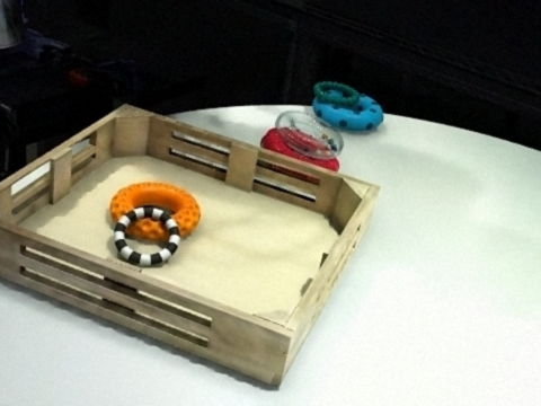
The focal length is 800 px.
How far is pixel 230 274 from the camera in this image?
0.736 m

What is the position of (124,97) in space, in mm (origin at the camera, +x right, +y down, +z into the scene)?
(-191, -138, 1045)

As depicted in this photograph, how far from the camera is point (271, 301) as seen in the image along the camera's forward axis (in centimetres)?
71.1

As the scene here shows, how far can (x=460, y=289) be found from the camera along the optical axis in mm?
787

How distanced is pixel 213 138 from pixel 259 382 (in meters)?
0.325

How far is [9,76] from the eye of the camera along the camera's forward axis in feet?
3.519

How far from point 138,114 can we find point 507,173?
0.483m

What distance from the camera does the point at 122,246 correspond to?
0.723 m

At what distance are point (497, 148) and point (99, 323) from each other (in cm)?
66.4

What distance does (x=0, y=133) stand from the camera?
926 millimetres

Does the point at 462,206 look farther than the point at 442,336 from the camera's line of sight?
Yes

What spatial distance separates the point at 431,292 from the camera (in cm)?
77.3

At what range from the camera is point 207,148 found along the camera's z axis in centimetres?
87.9

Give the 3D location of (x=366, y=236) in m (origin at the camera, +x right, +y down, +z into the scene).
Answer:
(0.101, 0.035, 0.844)

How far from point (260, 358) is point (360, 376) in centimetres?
9.2

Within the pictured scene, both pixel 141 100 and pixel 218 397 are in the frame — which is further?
pixel 141 100

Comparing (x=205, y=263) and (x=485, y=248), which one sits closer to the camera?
(x=205, y=263)
